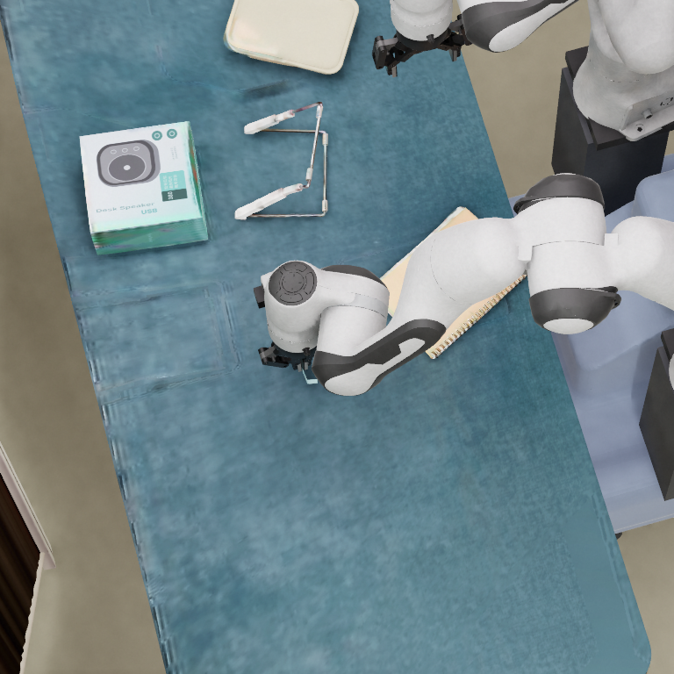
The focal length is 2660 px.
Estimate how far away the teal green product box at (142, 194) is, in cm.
418.9
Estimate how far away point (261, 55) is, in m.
4.277
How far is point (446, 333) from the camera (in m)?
4.144
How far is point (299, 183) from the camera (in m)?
4.143
